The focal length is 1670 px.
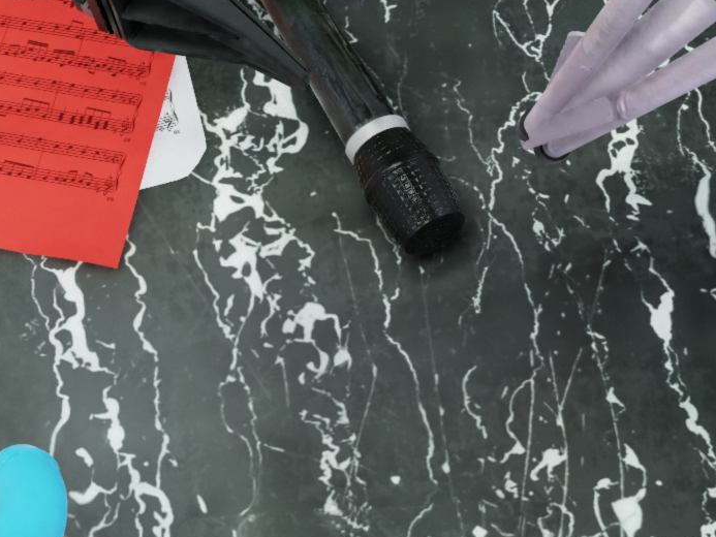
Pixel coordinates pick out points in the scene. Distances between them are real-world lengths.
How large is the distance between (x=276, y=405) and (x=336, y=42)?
20.8 cm

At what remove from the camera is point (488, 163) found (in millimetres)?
949

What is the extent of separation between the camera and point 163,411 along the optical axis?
0.907 m

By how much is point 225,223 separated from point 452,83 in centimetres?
15.5

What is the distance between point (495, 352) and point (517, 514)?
0.294 ft

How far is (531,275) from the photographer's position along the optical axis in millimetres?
923

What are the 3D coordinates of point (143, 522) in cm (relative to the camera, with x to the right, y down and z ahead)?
(-11.4, 13.4, 88.5)

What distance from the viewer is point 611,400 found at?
894mm

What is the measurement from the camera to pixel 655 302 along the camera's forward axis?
35.94 inches

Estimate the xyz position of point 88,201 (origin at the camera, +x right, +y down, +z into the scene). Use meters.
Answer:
(-0.153, -0.038, 0.952)

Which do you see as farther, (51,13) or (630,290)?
(51,13)

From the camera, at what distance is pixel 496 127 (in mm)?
957

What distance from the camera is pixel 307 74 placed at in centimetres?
66.2

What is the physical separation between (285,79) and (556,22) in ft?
1.141

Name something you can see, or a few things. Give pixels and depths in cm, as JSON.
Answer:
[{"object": "black cylinder", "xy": [433, 220], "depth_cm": 89.1}, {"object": "folded tripod", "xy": [577, 96], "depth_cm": 73.3}]

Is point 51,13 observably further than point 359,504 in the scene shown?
Yes

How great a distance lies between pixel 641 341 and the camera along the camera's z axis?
90.5cm

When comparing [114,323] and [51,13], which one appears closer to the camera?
[114,323]
